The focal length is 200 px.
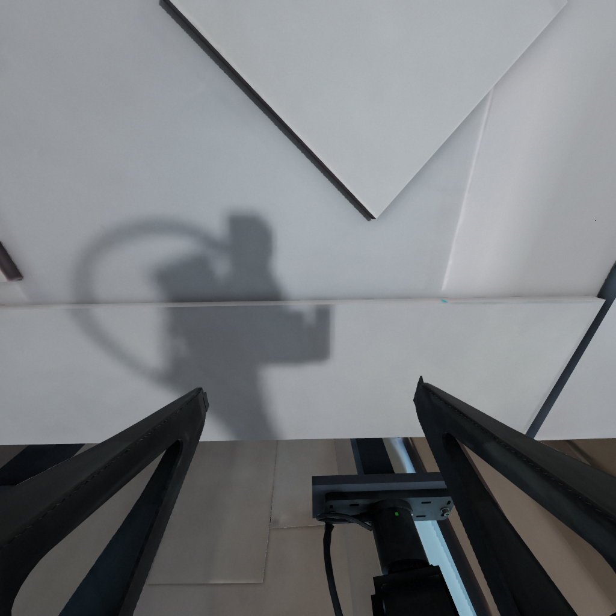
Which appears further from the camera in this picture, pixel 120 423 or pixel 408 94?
pixel 120 423

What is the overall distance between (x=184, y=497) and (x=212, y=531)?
180 mm

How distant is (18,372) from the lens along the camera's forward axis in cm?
22.8

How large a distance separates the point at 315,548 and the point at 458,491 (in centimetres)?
108.3

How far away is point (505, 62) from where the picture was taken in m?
0.139

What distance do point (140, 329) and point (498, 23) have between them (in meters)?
0.370

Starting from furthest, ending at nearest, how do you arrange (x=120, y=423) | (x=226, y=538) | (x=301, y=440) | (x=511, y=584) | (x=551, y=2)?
(x=301, y=440) → (x=226, y=538) → (x=120, y=423) → (x=551, y=2) → (x=511, y=584)

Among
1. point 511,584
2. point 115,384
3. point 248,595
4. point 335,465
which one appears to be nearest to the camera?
point 511,584

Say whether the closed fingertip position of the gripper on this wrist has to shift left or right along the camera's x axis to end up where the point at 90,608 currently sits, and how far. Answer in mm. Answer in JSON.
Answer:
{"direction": "left", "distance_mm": 56}

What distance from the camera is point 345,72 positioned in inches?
5.49

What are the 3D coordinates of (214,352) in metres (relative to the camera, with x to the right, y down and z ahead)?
(-0.102, 0.048, 0.223)

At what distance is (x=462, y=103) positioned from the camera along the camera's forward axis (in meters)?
0.147

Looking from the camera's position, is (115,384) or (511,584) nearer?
(511,584)

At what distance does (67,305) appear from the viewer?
0.679ft

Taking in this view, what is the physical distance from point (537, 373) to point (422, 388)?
280mm

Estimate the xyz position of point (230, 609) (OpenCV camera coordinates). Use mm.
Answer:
(-250, 967, 654)

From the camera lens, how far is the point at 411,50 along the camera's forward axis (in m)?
0.136

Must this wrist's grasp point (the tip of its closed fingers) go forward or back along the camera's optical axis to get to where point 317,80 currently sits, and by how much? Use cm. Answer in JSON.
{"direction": "forward", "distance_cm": 4.9}

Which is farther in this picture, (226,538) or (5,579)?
(226,538)

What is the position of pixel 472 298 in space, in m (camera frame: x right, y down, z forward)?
(0.174, -0.010, 0.216)

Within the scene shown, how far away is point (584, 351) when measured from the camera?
234mm

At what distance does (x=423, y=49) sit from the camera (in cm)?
13.6

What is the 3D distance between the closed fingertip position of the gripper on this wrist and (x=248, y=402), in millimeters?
193

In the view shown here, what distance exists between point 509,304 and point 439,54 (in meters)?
0.216

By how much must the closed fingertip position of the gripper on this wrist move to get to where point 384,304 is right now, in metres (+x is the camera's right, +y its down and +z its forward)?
(0.075, -0.043, 0.115)

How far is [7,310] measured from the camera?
199mm

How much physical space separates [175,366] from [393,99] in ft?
1.018
